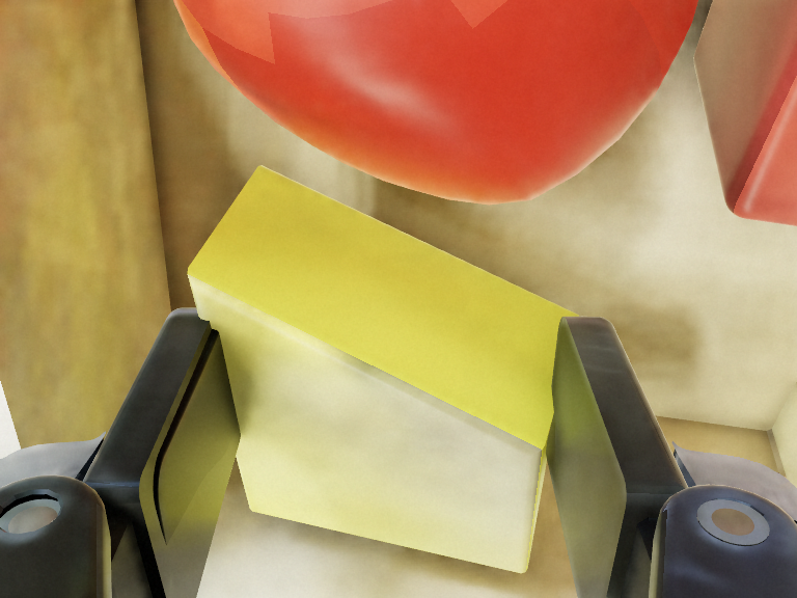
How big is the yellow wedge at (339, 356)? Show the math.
Physical size ≈ 4.6 cm
Opposite edges: (211, 327), (553, 406)
Size in the image = sqrt((553 - 211)^2 + (406 - 327)^2) = 351 px
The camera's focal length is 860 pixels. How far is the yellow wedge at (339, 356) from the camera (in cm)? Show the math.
Distance = focal length * physical size / size in the image = 860 * 4.6 / 351 = 11.3 cm
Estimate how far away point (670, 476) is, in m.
0.080
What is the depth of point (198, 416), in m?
0.098
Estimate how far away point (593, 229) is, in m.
0.149
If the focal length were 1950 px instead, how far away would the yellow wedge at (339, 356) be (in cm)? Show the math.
Distance = focal length * physical size / size in the image = 1950 * 4.6 / 351 = 25.6 cm
